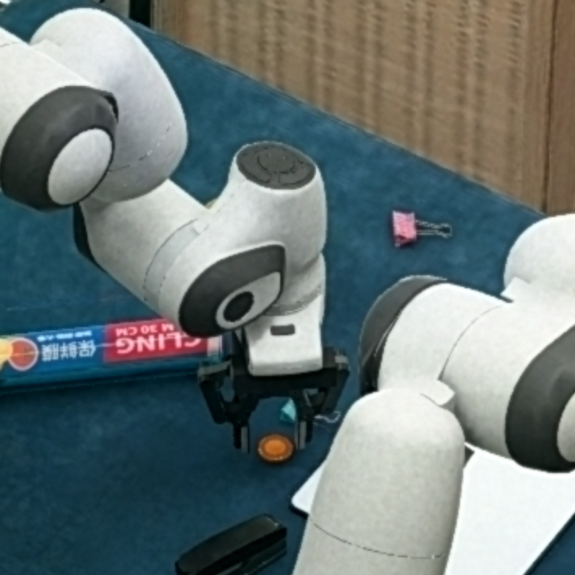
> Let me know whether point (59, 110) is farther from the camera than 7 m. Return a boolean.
false
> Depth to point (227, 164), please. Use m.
4.78
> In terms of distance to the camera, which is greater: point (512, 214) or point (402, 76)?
point (402, 76)
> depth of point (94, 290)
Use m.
4.66
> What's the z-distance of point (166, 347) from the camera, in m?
4.56
